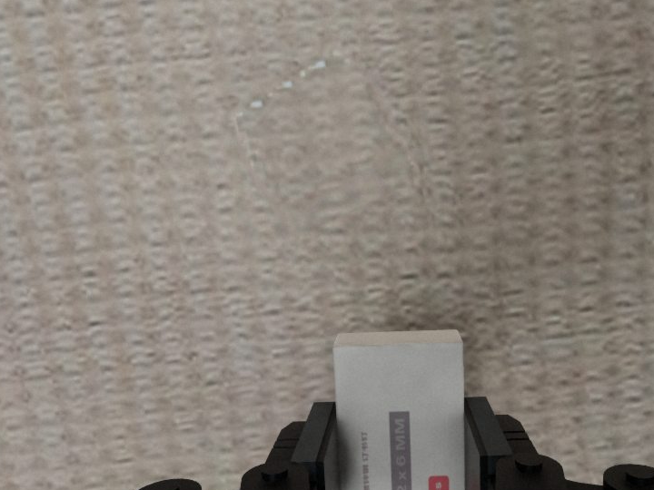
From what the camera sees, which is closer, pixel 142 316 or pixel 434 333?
pixel 434 333

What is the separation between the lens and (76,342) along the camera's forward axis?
0.679ft

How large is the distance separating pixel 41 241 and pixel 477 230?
139mm

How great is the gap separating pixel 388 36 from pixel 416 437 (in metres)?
0.118

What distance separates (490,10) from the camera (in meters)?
0.181

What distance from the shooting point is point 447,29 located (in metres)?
0.183

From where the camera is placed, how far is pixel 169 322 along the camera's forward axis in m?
0.202

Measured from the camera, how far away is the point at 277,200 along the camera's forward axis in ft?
0.637

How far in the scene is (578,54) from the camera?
179 millimetres

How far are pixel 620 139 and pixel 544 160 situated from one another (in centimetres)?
2.4

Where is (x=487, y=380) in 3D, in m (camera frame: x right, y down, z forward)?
(0.053, 0.045, 0.190)

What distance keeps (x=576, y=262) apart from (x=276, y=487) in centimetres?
12.5

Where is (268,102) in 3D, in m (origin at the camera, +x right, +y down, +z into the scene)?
(-0.017, -0.043, 0.192)

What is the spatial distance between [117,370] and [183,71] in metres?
0.098

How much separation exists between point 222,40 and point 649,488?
16.5 centimetres

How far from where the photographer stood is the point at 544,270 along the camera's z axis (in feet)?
0.607

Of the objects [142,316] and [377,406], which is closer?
[377,406]

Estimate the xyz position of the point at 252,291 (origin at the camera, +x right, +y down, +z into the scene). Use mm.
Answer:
(-23, 16, 198)

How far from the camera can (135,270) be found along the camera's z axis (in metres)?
0.202

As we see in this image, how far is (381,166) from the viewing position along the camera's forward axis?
189 millimetres
